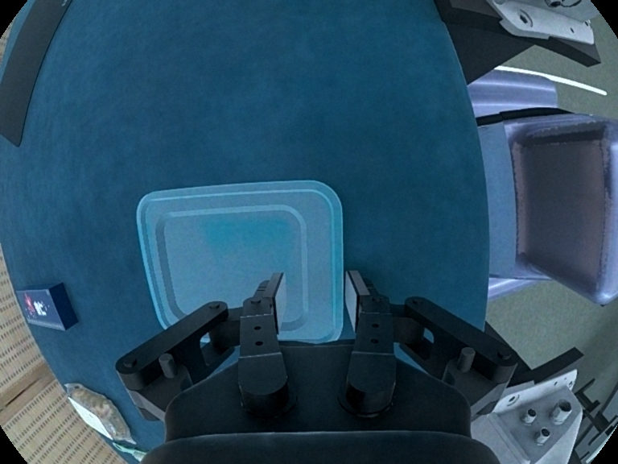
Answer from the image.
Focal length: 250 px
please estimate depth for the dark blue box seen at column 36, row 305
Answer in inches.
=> around 7.0in
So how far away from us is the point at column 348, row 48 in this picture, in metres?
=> around 0.130m
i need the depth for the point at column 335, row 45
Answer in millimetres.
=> around 130mm
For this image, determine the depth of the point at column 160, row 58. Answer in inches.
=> around 5.4in
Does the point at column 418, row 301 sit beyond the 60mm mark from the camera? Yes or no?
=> yes
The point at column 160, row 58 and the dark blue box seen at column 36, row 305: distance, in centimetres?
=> around 33.7cm
